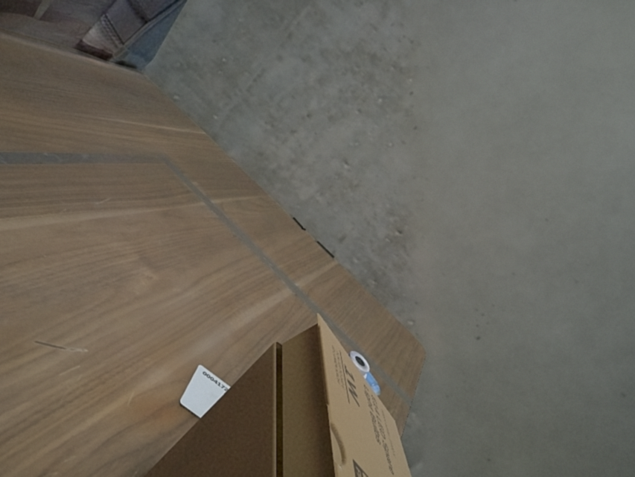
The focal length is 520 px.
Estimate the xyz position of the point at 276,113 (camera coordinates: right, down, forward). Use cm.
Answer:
(-7.4, -22.5, 93.7)

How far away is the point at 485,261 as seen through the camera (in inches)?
33.86

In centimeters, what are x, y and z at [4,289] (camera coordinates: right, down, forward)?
(-22.6, 3.7, 37.2)

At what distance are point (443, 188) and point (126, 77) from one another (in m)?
0.581

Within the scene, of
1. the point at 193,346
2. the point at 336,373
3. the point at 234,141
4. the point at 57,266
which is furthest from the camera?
the point at 234,141

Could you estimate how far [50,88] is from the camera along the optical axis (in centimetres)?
67.0

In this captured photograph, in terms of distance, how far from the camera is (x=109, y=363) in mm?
387

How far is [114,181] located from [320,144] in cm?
41.4

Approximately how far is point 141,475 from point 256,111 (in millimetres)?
725

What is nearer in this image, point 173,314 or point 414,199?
point 173,314

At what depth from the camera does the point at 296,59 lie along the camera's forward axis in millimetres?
914

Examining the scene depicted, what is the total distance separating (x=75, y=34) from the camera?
81.9 cm

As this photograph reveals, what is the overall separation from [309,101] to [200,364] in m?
0.585

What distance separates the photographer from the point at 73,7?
774 millimetres

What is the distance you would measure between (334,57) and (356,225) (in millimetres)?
292

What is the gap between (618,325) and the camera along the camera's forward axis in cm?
81.2

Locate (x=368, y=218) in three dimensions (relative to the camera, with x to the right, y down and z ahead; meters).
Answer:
(0.089, -0.035, 0.911)

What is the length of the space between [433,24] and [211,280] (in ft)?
1.834

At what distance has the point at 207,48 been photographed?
3.157 feet

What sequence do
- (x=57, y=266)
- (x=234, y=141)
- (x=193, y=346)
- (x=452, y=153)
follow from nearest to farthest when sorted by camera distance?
(x=57, y=266) < (x=193, y=346) < (x=452, y=153) < (x=234, y=141)

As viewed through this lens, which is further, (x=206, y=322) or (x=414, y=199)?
(x=414, y=199)

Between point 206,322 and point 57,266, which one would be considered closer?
point 57,266

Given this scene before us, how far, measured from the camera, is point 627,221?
0.791 metres
